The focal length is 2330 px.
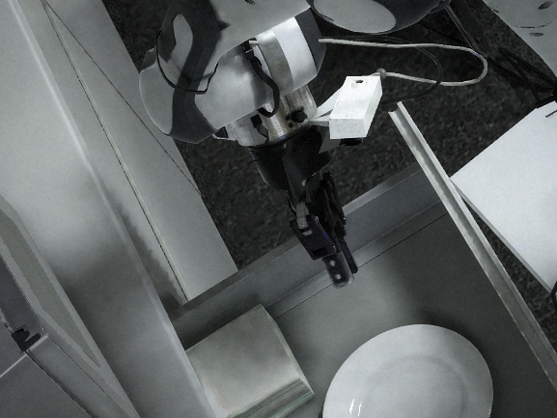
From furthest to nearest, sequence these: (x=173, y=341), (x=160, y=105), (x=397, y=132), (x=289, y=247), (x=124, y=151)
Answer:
(x=397, y=132), (x=124, y=151), (x=289, y=247), (x=173, y=341), (x=160, y=105)

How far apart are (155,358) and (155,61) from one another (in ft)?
1.12

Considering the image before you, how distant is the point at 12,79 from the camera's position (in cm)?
263.5

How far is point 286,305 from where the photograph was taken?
2578 mm

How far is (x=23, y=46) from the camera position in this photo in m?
2.65

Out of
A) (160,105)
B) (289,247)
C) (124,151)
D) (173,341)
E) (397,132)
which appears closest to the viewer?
(160,105)

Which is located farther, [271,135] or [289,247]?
[289,247]

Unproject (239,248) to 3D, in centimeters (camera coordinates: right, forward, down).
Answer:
(-5.9, 353.5, 6.0)

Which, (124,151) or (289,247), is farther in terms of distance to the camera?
(124,151)

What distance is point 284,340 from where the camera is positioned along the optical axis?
99.96 inches

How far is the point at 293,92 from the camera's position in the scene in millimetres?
2327

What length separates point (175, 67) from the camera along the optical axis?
2141mm

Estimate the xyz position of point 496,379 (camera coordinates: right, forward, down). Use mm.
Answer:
(227, 2430, 178)

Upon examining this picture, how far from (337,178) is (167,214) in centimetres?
63.0

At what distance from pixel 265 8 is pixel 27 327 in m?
0.37

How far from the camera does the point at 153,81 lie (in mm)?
2201

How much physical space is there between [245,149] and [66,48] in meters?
0.69

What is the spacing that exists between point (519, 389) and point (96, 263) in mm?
462

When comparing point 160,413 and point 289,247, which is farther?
point 289,247

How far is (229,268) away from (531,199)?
848 millimetres

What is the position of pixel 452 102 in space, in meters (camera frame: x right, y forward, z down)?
(0.262, 3.521, -0.160)

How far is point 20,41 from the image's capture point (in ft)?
8.73

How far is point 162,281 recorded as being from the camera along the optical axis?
2579mm
